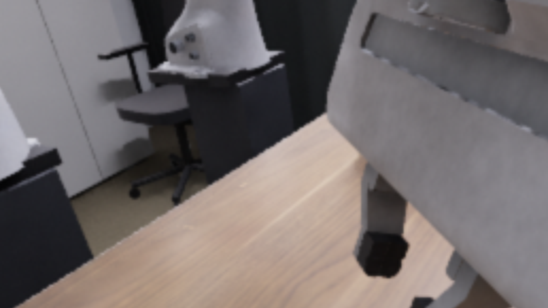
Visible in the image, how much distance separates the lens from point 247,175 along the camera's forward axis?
0.527 meters

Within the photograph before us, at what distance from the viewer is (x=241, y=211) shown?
1.486 ft

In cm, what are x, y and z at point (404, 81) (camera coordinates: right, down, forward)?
(4.7, -2.4, 18.1)

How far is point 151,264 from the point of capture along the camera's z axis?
391 mm

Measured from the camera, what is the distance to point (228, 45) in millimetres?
908

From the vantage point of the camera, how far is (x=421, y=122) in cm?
16.4

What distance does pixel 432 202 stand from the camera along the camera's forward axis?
148 millimetres

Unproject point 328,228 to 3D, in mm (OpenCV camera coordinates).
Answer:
(46, 64, 401)

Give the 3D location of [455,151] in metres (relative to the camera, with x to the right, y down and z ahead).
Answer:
(0.053, 0.000, 0.143)

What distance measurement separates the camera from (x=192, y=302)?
33.6 cm

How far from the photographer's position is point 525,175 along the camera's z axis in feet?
0.374

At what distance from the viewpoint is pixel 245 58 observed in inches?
36.15
